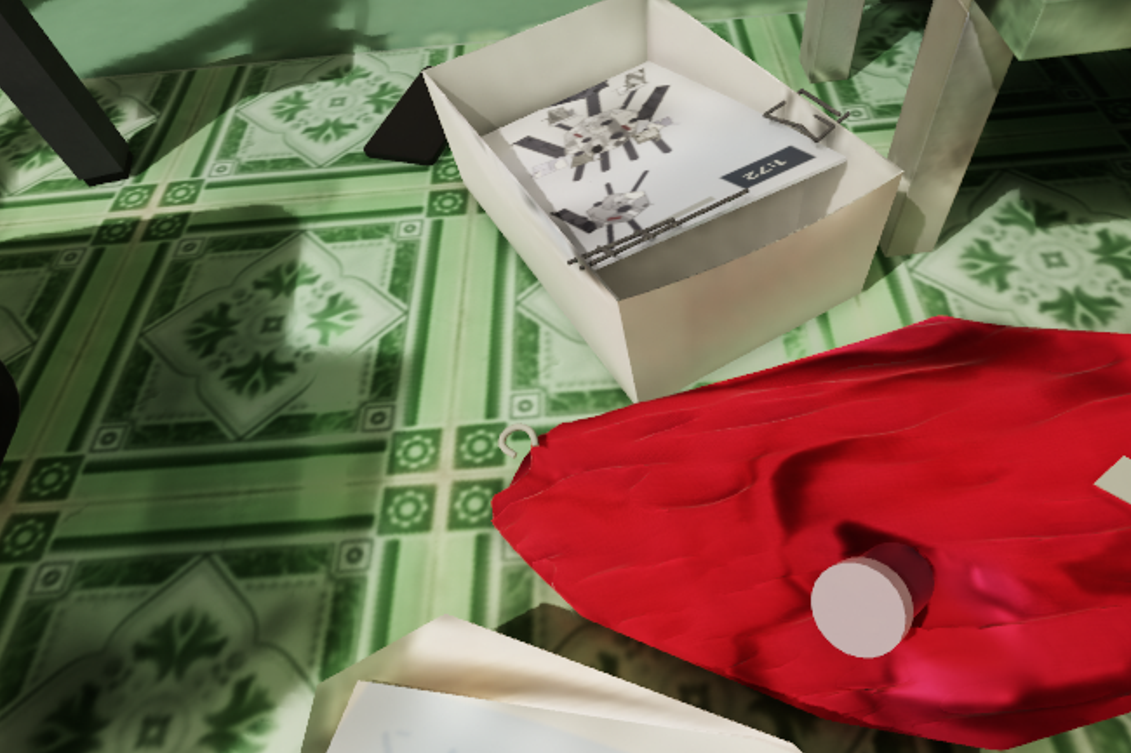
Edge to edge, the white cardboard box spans 23.8 centimeters.
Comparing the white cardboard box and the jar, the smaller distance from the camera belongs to the jar.
